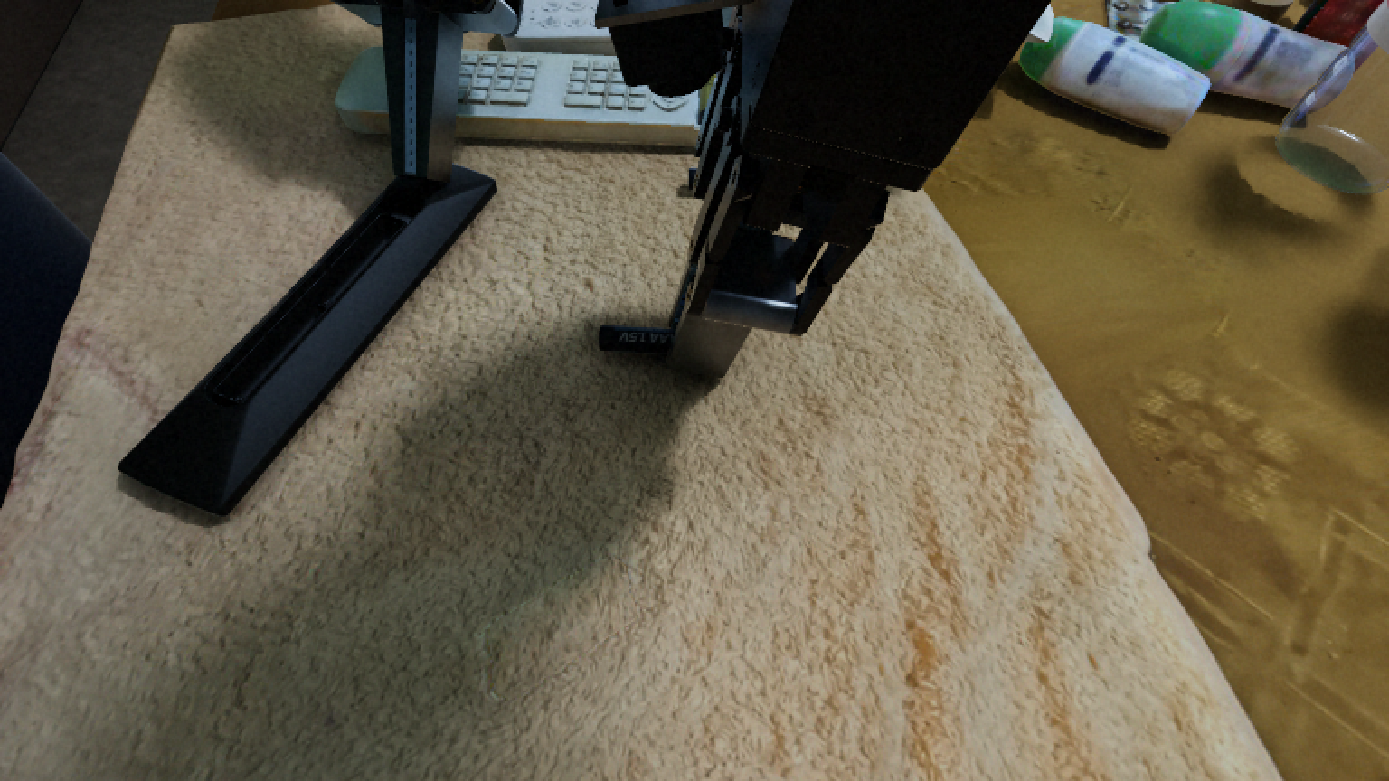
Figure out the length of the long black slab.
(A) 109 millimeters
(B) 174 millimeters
B
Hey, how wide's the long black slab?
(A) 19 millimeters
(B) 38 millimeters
B
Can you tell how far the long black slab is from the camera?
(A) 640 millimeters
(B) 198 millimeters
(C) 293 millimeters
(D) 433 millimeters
C
